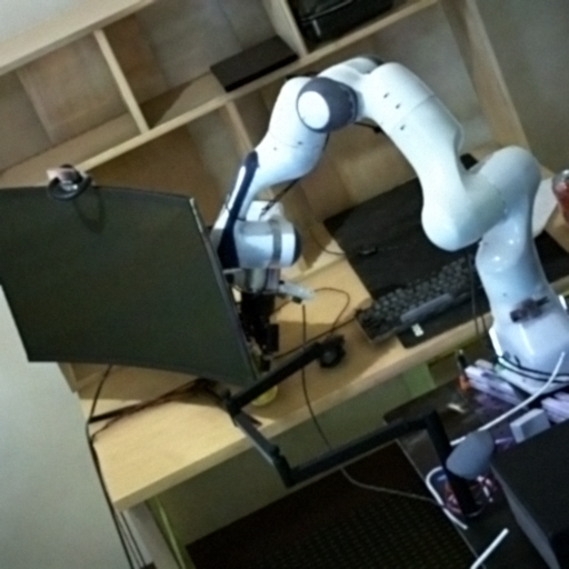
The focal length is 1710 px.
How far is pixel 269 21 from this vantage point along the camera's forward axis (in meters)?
4.038

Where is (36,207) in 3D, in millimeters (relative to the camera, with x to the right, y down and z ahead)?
(-520, -162, 3580)

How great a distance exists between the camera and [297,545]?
14.862ft

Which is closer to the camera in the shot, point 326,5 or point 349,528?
point 326,5

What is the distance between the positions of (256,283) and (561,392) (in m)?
0.710

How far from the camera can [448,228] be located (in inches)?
117.36

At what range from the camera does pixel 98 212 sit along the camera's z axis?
3.459 metres

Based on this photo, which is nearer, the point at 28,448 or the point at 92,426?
the point at 92,426

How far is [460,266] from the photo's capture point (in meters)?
3.674

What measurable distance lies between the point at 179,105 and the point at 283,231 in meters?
0.650

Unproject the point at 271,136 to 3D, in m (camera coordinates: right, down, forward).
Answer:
(-0.024, -0.281, 3.241)

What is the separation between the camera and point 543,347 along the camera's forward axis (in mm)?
3062

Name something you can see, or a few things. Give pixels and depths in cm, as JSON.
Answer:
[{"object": "black computer mouse", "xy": [337, 346], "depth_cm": 357.9}, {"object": "flat black box", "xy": [255, 62], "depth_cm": 388.6}, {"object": "computer monitor", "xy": [69, 275], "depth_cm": 361.9}]

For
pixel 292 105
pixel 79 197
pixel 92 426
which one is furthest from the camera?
pixel 92 426

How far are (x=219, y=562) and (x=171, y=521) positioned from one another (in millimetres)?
182

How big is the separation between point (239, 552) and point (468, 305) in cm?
126.4

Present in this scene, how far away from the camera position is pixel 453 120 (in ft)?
10.022

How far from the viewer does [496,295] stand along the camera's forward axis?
310.2 centimetres
